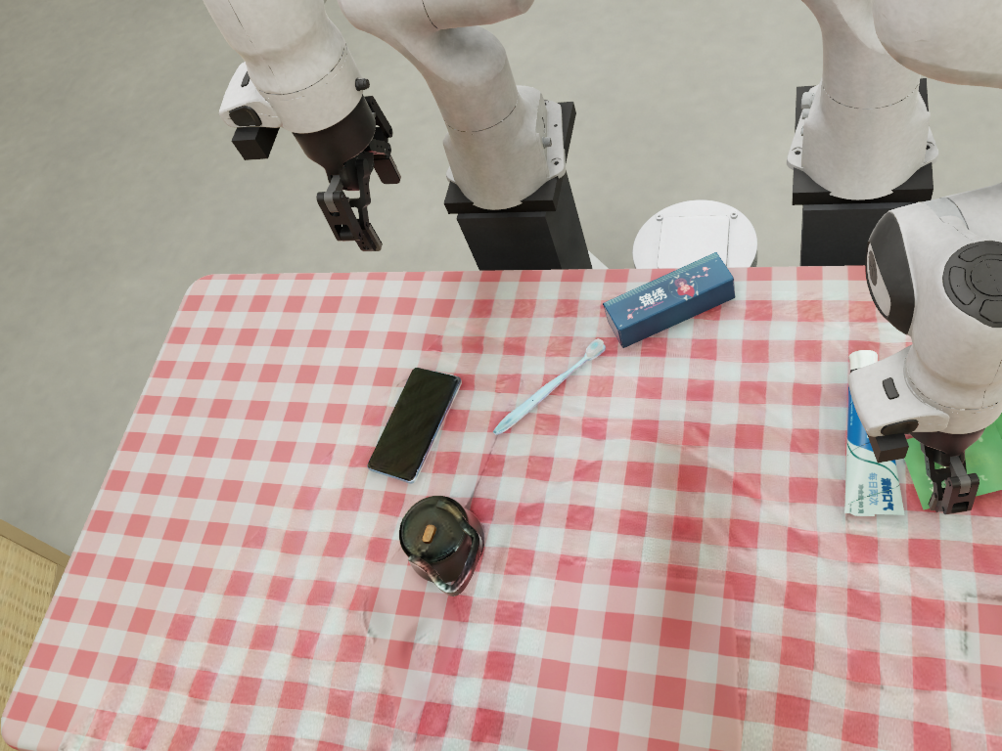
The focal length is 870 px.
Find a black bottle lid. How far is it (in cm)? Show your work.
Pixel: (446, 530)
Edges: (418, 574), (464, 508)
Apparent size = sqrt((464 - 418)^2 + (574 - 508)^2) = 80 px
Actual size: about 9.8 cm
Depth = focal length * actual size / apparent size = 870 * 9.8 / 80 = 106.6 cm
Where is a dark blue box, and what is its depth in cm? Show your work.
Pixel: (674, 298)
Edges: (610, 326), (730, 272)
Apparent size = sqrt((730 - 610)^2 + (326 - 272)^2) = 132 px
Actual size: about 16.3 cm
Depth = focal length * actual size / apparent size = 870 * 16.3 / 132 = 107.4 cm
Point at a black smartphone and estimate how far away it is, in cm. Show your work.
Pixel: (413, 445)
Edges: (389, 477), (438, 372)
Apparent size = sqrt((438 - 389)^2 + (477 - 372)^2) = 116 px
Actual size: about 15.7 cm
Depth = focal length * actual size / apparent size = 870 * 15.7 / 116 = 117.8 cm
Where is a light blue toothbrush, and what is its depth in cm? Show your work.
Pixel: (515, 416)
Edges: (495, 434), (603, 342)
Apparent size = sqrt((603 - 495)^2 + (434 - 342)^2) = 142 px
Actual size: about 18.3 cm
Depth = focal length * actual size / apparent size = 870 * 18.3 / 142 = 112.1 cm
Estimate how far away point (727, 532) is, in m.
0.969
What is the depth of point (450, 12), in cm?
102.2
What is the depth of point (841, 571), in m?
0.917
